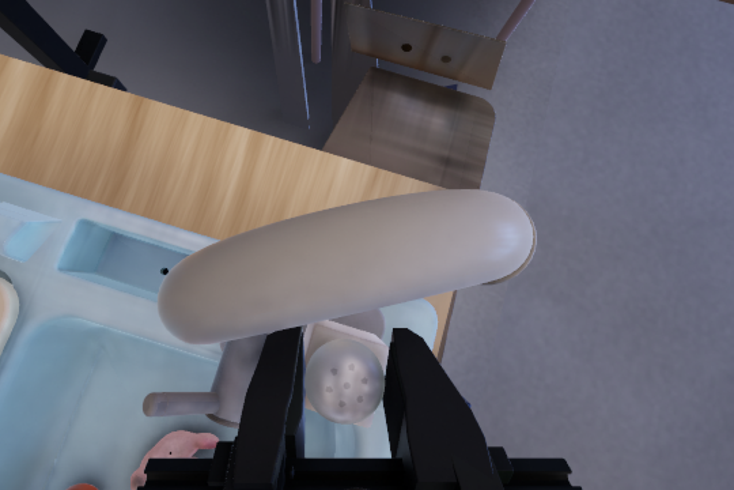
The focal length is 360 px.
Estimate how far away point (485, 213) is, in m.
0.062
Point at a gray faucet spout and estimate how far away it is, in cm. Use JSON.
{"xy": [219, 304], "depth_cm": 6.0}
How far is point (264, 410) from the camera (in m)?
0.087
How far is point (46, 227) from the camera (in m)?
0.215
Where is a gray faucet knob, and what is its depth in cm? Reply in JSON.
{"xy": [212, 404], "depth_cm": 15.2}
